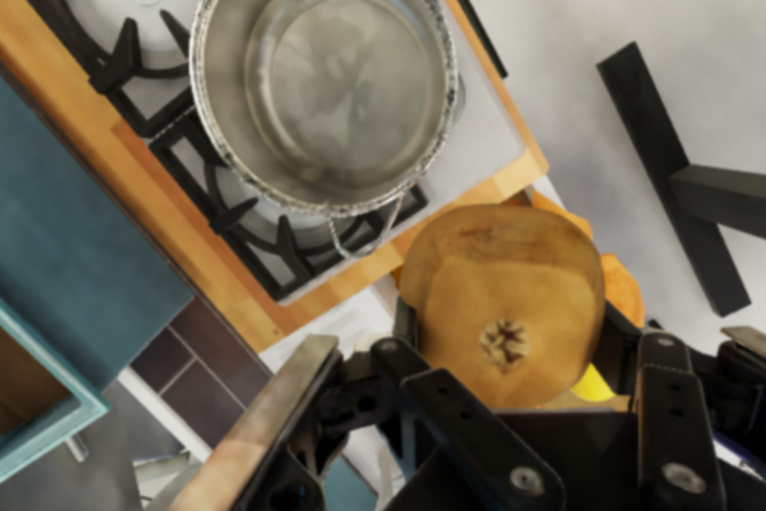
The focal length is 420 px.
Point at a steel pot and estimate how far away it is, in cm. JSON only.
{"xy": [325, 68], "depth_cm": 24.6}
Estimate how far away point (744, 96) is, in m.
0.800
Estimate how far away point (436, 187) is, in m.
0.290
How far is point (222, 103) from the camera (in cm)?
21.8
